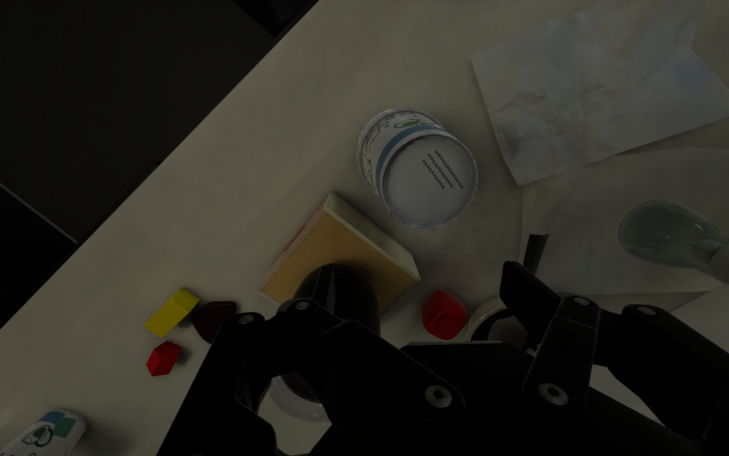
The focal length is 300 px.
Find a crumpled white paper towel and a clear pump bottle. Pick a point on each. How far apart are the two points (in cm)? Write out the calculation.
Crumpled white paper towel: at (616, 84), depth ≈ 31.8 cm
Clear pump bottle: at (682, 231), depth ≈ 31.6 cm
Offset across the image ≈ 17.0 cm
Depth offset = 31.8 - 31.6 = 0.2 cm
Distance = sqrt(offset across the image^2 + depth offset^2) = sqrt(17.0^2 + 0.2^2) = 17.0 cm
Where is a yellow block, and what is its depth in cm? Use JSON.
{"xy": [163, 320], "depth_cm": 38.4}
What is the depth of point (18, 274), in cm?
129.1
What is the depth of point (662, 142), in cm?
34.5
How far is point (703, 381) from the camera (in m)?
0.080
